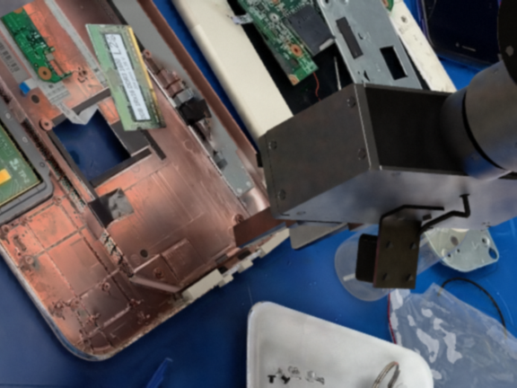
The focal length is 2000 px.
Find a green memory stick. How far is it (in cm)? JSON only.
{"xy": [131, 68], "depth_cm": 114.1}
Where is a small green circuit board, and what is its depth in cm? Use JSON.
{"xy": [21, 30], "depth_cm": 110.6}
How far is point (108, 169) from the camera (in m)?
1.117
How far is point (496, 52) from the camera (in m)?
1.343
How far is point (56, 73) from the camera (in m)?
1.112
